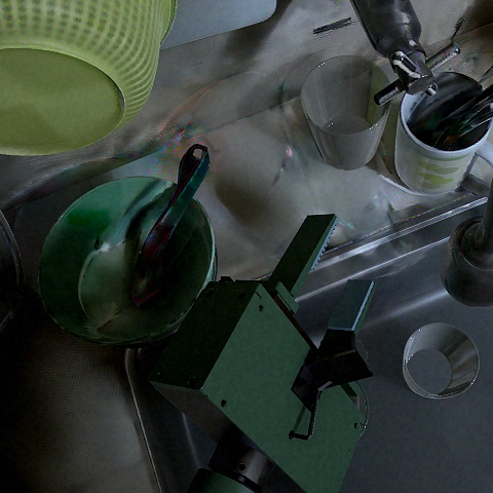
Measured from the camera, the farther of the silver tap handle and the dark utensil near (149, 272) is the dark utensil.
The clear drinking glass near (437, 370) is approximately 7.1 cm in width.
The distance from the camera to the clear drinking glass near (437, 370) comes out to 65.7 cm.
